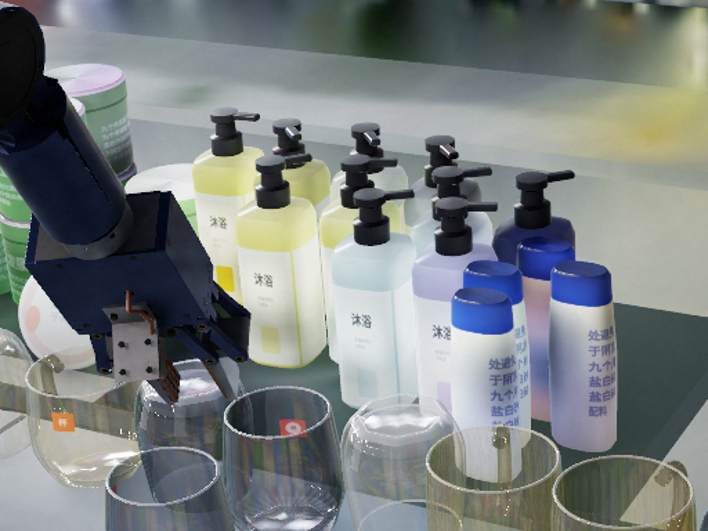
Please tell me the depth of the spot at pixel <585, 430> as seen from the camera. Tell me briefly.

About 1.37m from the camera.

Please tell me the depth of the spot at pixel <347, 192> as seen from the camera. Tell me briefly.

About 1.48m from the camera.

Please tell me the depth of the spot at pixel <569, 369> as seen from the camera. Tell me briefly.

About 1.35m from the camera.

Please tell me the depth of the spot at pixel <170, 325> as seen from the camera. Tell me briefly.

About 1.02m from the camera.

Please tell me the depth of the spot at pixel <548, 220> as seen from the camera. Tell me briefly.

About 1.42m from the camera.

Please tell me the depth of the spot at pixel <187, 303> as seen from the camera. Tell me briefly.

About 0.99m from the camera.

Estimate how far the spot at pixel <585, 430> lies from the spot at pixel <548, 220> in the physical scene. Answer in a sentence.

That's roughly 0.18m.

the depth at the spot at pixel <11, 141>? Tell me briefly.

Depth: 0.87m.

